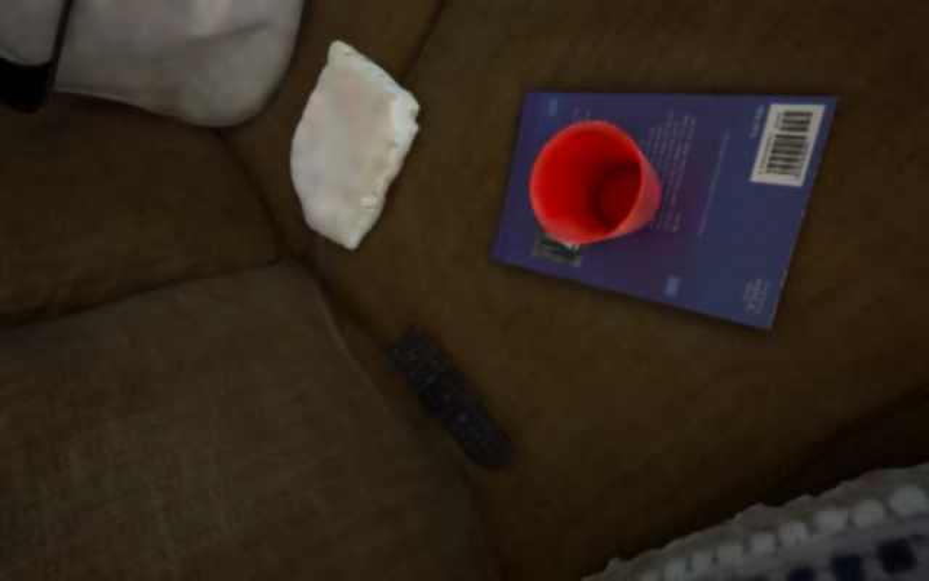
Which of these is closer to the viewer: the red cup or the white cloth located at <354, 151>? Answer in a sentence.
The red cup is in front.
The red cup less wide than 10 cm? Write 1 for yes and 0 for no.
1
How long is the white cloth located at <354, 151>, as best you can tell? Give it in cm. Tell me briefly.
Approximately 20.5 cm.
